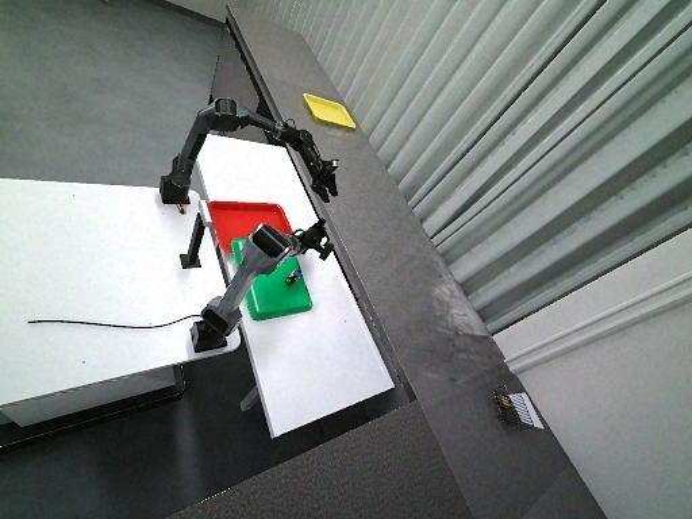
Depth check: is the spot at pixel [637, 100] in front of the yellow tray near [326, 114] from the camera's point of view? Yes
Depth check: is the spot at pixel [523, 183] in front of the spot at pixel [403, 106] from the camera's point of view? Yes
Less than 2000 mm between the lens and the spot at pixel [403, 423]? Yes
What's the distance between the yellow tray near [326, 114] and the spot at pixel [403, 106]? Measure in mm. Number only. 483
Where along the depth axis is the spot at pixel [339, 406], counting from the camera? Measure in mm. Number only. 1037
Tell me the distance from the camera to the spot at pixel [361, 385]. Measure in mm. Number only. 1118
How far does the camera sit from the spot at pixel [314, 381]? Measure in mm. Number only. 1044
